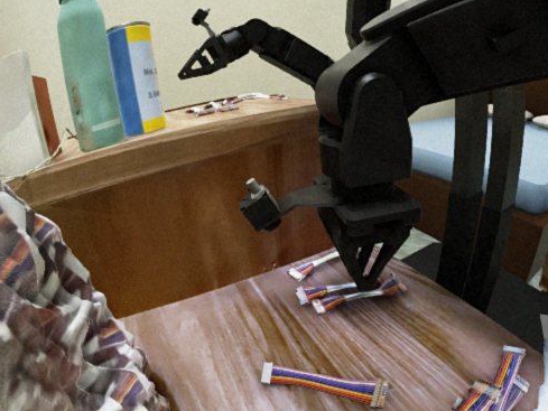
| real distance the surface at (290, 156) to the teal bottle at (98, 90) | 22.5 cm. |
| camera range to the teal bottle at (98, 90) | 27.5 cm. |
| depth of the surface at (99, 157) | 26.0 cm. |
| depth at the surface at (233, 143) | 31.5 cm. |
